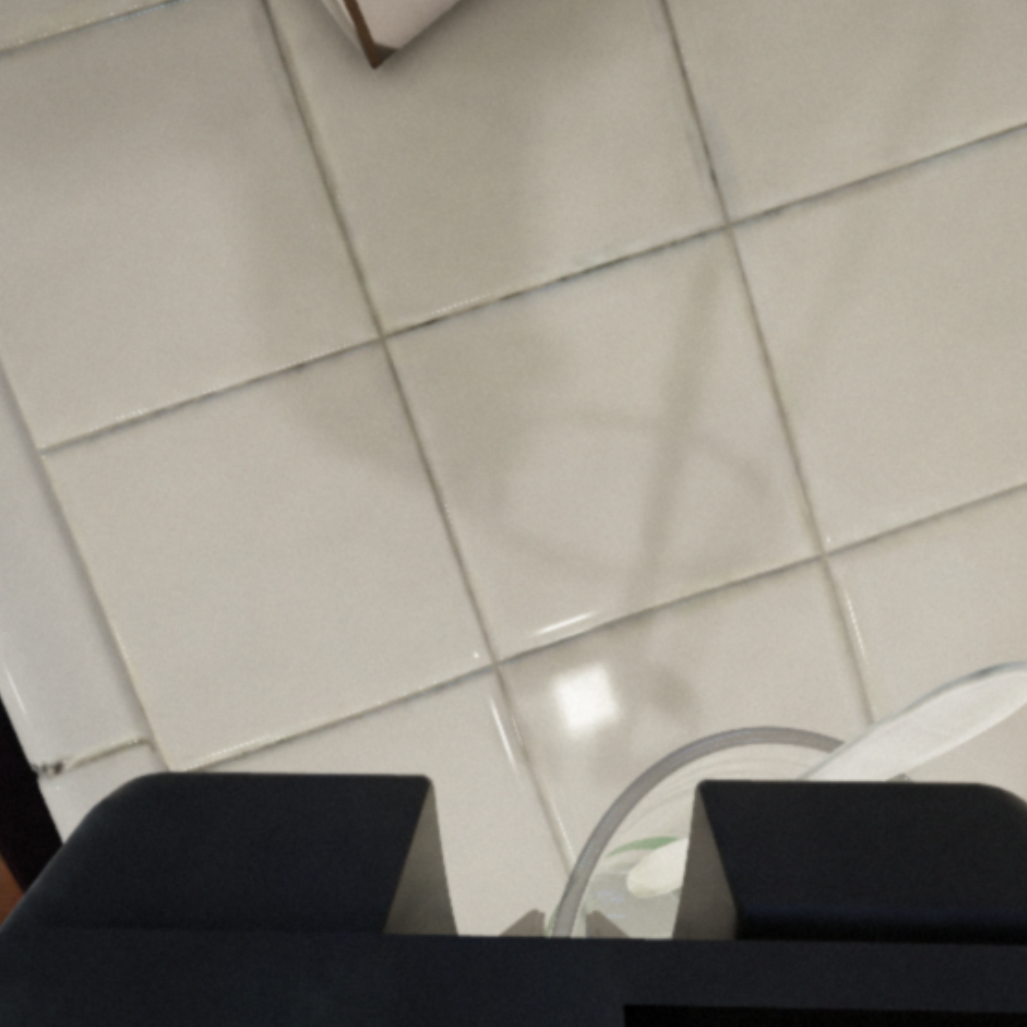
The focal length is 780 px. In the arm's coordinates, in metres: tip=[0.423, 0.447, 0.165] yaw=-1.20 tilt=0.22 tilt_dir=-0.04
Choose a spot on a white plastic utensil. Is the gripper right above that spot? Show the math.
White plastic utensil: pixel (882, 749)
Where the gripper would land: (533, 671)
Gap right in the picture: about 0.056 m
Gap up in the picture: about 0.034 m (as if seen from straight overhead; perspective puts the point's pixel below the landing spot)
Picture right, in the arm's axes = (cos(yaw), sin(yaw)) = (cos(-1.20), sin(-1.20)) = (0.362, -0.932)
Picture up, in the arm's axes = (-sin(yaw), cos(yaw)) = (0.932, 0.362)
Move = gap right * picture right + gap up * picture up = 0.056 * (0.362, -0.932) + 0.034 * (0.932, 0.362) = (0.052, -0.040) m
Goal = tip + move = (0.423, 0.447) + (0.052, -0.040) = (0.475, 0.407) m
Length of the move = sqrt(0.052^2 + (-0.040)^2) = 0.066 m
Lined up (within 0.02 m)? 0.066 >= 0.02, so no
